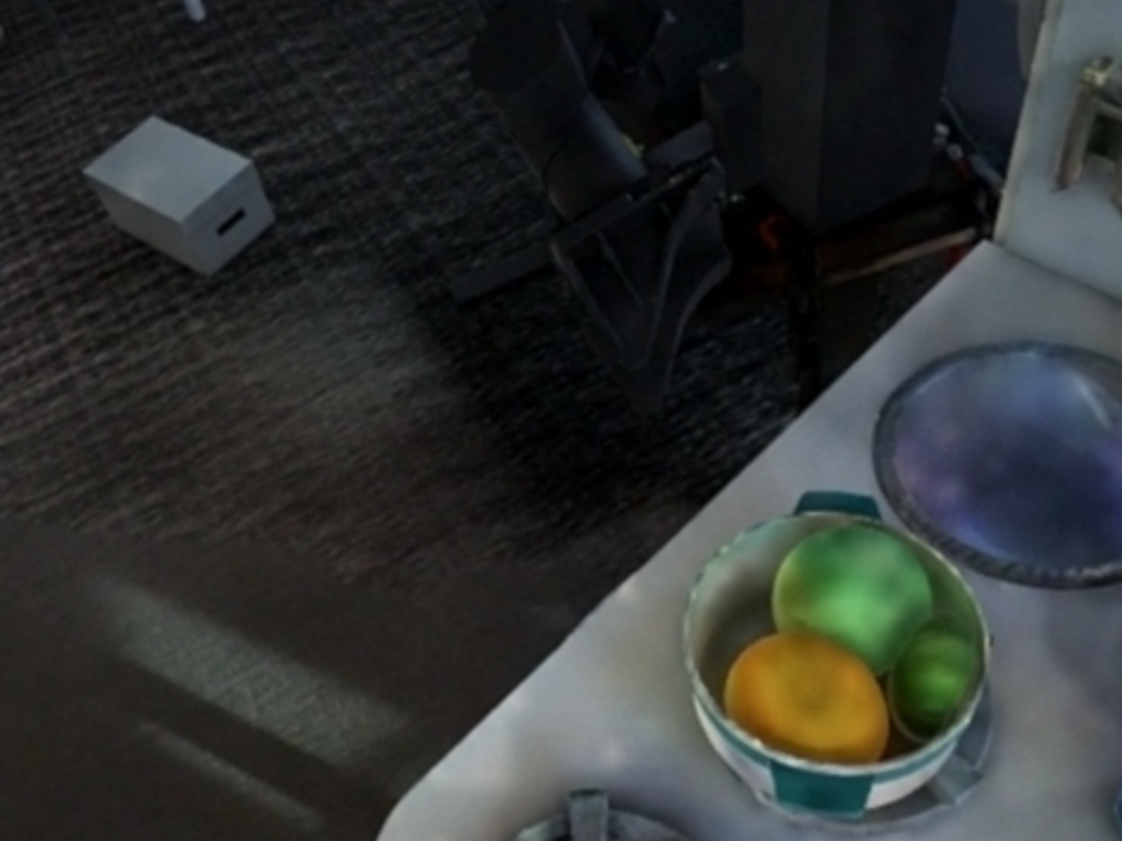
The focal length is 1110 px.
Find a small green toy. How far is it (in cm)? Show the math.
Pixel: (932, 646)
Opposite edges: (902, 730), (958, 619)
Size in the image = √((958 − 902)² + (730 − 619)²) = 124 px
Physical size ≈ 5.4 cm
Distance from the camera = focal length × physical size ÷ size in the image = 1110 × 5.4 ÷ 124 = 48.3 cm
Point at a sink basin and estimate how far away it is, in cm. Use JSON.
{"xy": [1073, 434], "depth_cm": 65.0}
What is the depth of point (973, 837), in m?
0.494
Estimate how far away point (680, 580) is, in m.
0.600
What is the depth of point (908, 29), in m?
1.037
